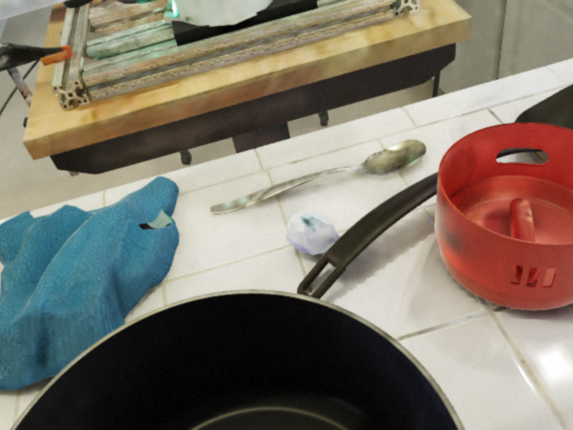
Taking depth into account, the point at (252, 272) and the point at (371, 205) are 0.117 meters apart.
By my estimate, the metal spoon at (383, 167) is 0.506 meters from the camera.
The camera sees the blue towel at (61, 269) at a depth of 0.405 meters.
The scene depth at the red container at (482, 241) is 0.348 meters.
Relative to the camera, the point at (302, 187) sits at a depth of 0.506 meters.
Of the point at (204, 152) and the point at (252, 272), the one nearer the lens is the point at (252, 272).
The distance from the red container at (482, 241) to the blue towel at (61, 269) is 0.293 meters.
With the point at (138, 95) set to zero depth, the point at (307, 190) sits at -0.244 meters.
